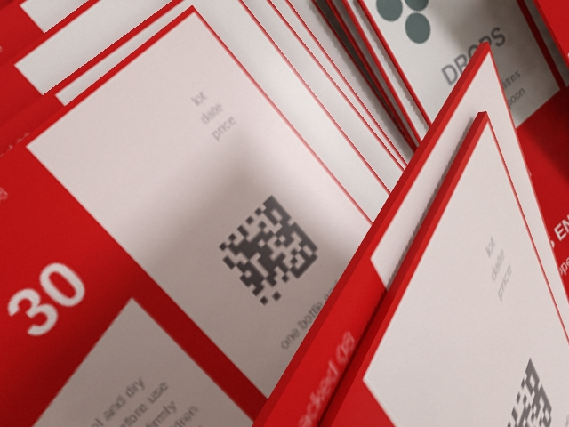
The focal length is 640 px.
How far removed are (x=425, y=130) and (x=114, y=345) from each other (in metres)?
0.108

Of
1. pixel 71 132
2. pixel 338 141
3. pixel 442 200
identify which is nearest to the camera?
pixel 442 200

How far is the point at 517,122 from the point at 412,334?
0.133m

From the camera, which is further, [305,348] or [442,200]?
[442,200]

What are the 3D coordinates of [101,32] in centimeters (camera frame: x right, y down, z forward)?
(-4.5, -4.5, 15.8)

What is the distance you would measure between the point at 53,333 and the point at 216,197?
50 mm

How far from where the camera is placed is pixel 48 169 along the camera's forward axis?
148 millimetres

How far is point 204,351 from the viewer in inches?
6.26

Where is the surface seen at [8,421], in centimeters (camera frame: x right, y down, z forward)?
(-6.1, 4.6, 14.2)

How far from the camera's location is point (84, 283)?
0.149m

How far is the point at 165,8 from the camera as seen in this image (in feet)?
0.534

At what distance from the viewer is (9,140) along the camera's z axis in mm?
147

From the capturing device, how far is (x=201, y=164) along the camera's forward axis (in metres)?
0.161

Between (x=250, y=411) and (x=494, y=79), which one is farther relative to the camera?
(x=250, y=411)

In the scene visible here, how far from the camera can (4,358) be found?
142mm

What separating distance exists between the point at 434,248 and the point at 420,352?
16mm

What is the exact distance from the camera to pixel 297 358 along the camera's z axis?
0.259ft

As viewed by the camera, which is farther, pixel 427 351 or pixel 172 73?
pixel 172 73

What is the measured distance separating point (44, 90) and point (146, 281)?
0.052 meters

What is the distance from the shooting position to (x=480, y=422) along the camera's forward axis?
0.112 meters

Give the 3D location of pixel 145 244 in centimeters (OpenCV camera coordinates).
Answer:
(-3.4, 0.7, 15.5)

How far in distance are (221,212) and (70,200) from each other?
1.44 inches

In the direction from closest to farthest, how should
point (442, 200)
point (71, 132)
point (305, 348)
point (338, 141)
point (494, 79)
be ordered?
point (305, 348)
point (442, 200)
point (494, 79)
point (71, 132)
point (338, 141)
